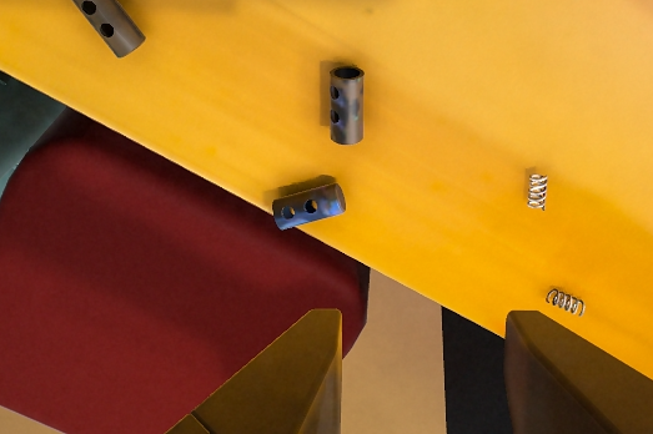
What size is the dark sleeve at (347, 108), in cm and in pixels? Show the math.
Physical size ≈ 2.0 cm
Opposite edges: (347, 66), (347, 145)
Apparent size = 145 − 66 = 79 px
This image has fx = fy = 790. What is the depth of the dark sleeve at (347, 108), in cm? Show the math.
Depth = focal length × physical size / apparent size = 790 × 2.0 / 79 = 20.0 cm
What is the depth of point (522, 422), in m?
0.09
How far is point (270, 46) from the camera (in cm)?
19.5
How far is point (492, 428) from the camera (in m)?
0.47
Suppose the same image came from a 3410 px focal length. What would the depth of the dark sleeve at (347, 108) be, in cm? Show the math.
Depth = focal length × physical size / apparent size = 3410 × 2.0 / 79 = 86.3 cm
